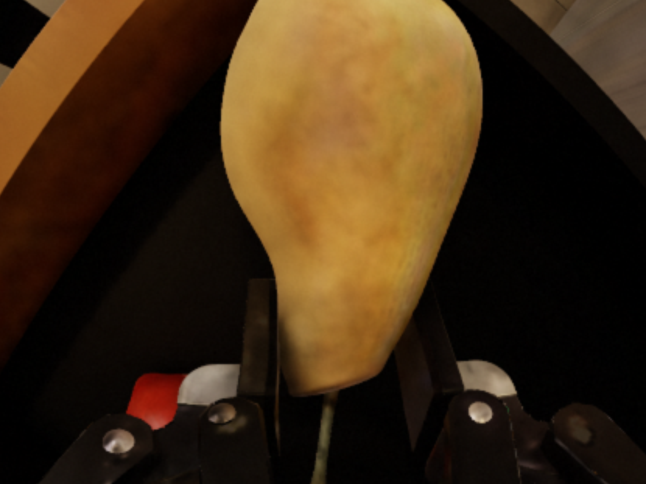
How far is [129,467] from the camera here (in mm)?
69

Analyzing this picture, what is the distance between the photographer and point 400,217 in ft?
0.31

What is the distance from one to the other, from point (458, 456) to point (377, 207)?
4.7 cm

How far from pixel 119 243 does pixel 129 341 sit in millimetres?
39

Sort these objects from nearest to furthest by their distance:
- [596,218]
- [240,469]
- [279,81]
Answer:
[240,469] < [279,81] < [596,218]

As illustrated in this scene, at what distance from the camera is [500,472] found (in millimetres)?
70

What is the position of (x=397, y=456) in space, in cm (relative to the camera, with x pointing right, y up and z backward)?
(3.2, -8.8, -19.2)

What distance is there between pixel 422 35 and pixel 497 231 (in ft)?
0.37

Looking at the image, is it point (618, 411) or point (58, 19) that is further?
point (618, 411)

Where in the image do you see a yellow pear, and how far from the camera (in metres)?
(402, 128), 0.090 metres

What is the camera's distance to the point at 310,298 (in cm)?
9.9

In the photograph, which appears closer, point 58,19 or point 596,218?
point 58,19

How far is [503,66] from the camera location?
0.14 metres

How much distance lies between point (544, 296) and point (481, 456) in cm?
13.5

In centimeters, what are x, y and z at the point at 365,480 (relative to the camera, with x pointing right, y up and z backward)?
(1.9, -9.9, -19.2)

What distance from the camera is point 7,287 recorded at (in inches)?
5.51

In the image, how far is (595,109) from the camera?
0.426 ft

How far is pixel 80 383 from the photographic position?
185 millimetres
